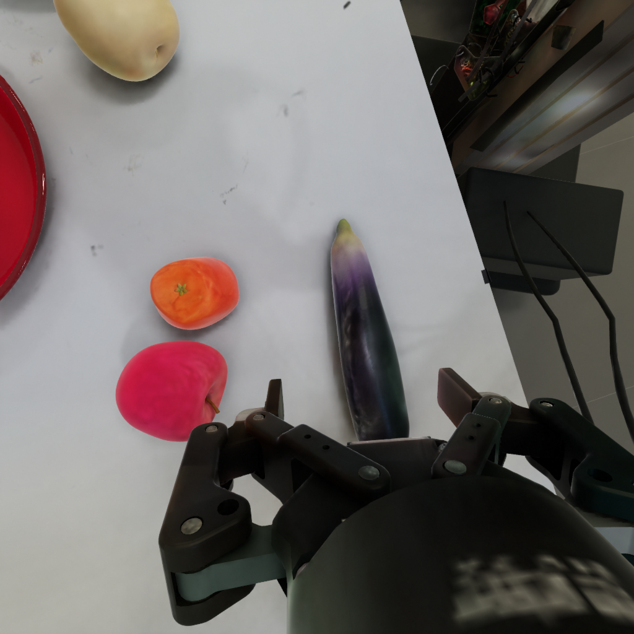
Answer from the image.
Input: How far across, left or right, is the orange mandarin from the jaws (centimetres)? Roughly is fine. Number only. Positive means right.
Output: -10
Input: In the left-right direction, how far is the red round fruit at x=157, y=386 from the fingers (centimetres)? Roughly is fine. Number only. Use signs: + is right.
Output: -12
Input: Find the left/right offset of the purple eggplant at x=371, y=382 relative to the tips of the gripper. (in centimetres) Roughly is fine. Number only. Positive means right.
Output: 2
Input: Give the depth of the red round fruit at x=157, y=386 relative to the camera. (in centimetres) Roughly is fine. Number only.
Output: 23
